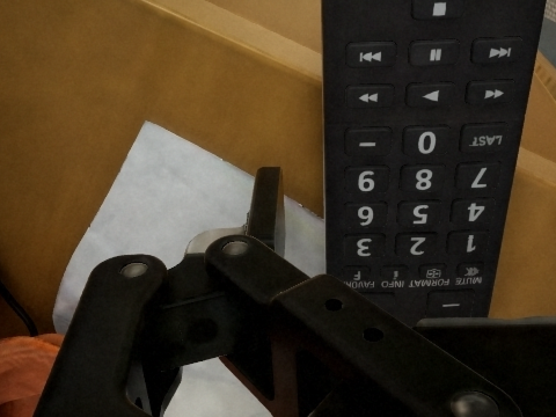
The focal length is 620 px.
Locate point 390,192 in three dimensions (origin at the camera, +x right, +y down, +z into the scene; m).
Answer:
(0.029, -0.004, 0.159)

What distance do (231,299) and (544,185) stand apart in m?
0.115

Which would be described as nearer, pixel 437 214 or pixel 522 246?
pixel 437 214

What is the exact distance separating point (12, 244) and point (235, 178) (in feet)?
0.253

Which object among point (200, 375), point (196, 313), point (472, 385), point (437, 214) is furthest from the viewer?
point (200, 375)

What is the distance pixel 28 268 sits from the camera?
20.6 cm

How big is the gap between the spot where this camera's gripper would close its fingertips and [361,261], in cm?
3.1

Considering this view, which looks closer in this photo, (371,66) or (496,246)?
(371,66)

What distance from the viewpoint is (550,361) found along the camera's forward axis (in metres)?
0.092

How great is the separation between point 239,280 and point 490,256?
89mm

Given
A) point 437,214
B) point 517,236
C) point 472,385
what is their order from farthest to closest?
point 517,236, point 437,214, point 472,385

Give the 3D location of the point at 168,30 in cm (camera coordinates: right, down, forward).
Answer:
(-2.8, -4.6, 16.2)

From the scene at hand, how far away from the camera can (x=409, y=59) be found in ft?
0.453

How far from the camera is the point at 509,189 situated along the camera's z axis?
0.159 meters

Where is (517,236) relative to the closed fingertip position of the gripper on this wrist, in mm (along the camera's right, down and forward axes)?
(34, 18, 24)

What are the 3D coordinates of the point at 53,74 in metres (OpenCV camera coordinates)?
(-0.060, -0.036, 0.169)

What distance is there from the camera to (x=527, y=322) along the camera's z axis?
0.102 m

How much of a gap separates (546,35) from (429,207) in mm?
430

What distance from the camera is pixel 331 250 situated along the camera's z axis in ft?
0.559

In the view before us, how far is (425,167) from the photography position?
0.153 metres

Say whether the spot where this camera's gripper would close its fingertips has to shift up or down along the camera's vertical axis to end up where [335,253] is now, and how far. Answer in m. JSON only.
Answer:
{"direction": "down", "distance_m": 0.021}

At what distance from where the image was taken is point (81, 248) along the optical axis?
7.81 inches

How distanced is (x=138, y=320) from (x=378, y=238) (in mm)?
80

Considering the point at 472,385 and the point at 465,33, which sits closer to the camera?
the point at 472,385

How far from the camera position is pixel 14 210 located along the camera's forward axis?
0.194m

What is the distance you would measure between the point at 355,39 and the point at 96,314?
0.080 meters

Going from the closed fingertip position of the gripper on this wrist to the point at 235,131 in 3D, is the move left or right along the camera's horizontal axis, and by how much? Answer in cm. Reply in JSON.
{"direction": "left", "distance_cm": 5.5}
